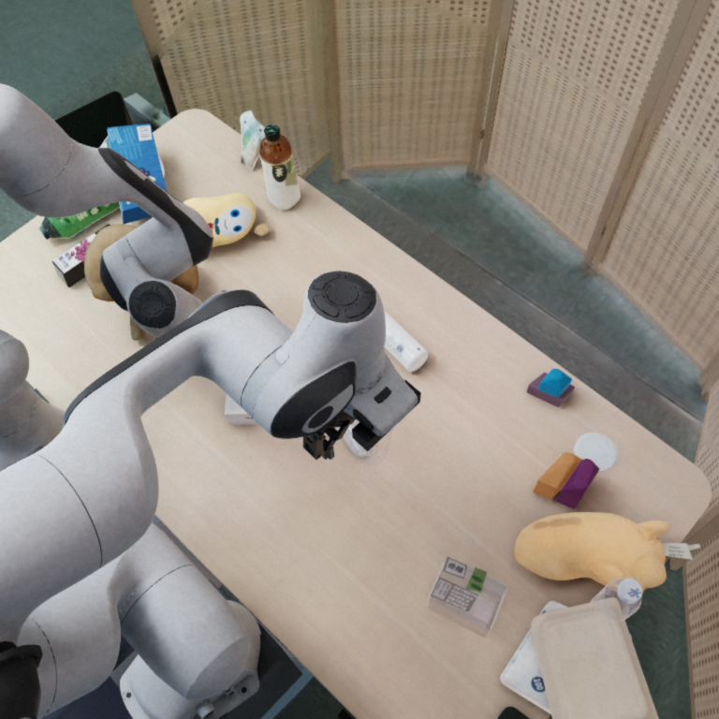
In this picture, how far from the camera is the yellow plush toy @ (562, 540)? 1.21 metres.
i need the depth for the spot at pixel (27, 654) 0.60 metres.
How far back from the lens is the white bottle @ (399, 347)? 1.42 metres.
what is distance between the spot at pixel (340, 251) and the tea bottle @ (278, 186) 0.18 metres.
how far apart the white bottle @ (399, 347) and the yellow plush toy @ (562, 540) 0.44 metres.
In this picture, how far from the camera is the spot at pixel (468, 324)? 1.49 metres.
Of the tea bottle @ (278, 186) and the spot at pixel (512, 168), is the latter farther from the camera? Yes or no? Yes.
